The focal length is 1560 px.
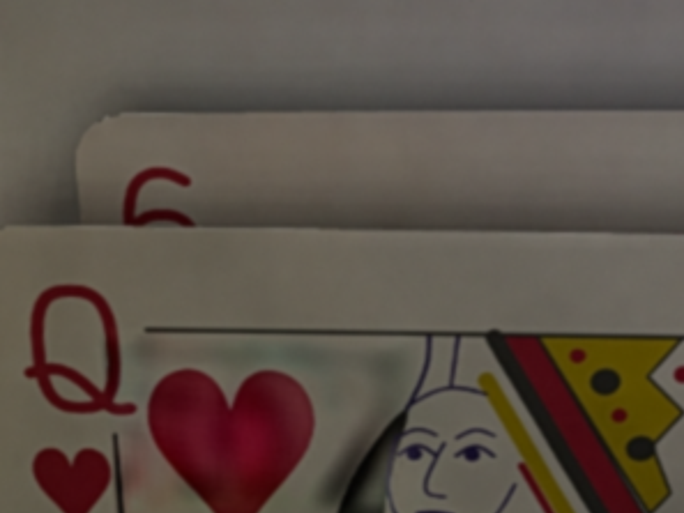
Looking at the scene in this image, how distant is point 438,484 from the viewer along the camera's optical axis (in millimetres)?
101

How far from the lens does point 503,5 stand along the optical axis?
0.106 metres

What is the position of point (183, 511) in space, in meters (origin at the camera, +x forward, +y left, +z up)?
(0.102, 0.010, -0.017)

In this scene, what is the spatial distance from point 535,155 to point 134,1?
0.096 feet

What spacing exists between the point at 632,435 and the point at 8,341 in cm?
4.0

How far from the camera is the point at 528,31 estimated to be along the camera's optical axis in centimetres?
10.6

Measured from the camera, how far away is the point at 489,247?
94 millimetres

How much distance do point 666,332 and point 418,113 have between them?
0.076 ft

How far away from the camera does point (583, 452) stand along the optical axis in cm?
9.9

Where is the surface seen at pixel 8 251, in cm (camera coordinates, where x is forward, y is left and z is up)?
(9.6, 2.0, 0.0)

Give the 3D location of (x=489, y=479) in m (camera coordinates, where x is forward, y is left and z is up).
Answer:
(0.100, -0.009, -0.014)

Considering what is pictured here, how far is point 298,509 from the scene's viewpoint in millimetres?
102

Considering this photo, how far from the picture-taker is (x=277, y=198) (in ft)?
0.356

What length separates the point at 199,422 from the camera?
0.327ft

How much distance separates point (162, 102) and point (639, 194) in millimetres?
34

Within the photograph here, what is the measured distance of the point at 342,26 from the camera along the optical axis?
10.7 cm

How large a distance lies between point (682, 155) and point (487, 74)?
0.015m
